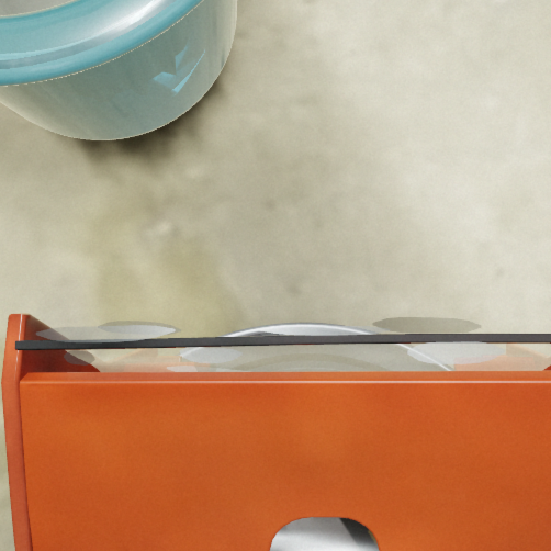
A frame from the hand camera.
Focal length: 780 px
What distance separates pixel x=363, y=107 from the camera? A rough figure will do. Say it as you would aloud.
Seventeen centimetres.
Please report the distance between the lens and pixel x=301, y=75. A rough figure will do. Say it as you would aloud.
Seventeen centimetres.
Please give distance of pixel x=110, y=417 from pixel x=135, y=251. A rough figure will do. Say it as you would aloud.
Ten centimetres.
